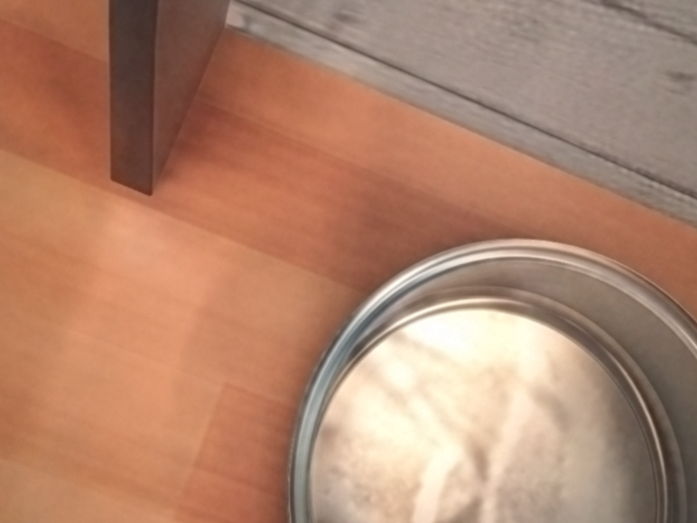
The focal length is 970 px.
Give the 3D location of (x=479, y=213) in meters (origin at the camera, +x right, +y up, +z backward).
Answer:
(0.031, 0.011, -0.228)

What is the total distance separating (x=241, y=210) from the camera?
216 mm

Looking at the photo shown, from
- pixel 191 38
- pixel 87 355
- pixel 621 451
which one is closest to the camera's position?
pixel 191 38

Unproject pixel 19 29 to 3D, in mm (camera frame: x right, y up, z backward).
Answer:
(-73, 52, -214)

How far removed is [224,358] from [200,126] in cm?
5.3

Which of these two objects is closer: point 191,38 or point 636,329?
point 191,38

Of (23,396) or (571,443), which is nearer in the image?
(23,396)

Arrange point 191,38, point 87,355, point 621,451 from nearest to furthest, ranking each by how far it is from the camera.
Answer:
point 191,38
point 87,355
point 621,451

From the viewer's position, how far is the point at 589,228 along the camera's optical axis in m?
0.234

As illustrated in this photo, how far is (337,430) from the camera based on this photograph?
209mm

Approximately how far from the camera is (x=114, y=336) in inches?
8.00

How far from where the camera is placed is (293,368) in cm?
21.0

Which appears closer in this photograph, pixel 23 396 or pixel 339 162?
pixel 23 396

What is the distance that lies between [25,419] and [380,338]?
7.7cm

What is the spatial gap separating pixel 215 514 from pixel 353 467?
0.031m

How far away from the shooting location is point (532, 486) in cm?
21.6

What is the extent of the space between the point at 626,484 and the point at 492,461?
0.032m

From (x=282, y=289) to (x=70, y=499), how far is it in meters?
0.062

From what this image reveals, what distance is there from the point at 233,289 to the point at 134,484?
0.150 feet

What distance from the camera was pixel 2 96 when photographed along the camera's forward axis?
20.9cm

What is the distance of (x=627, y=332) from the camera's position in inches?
8.51

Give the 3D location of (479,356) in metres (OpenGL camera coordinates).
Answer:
(0.030, -0.021, -0.220)

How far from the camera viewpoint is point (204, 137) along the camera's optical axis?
218 mm
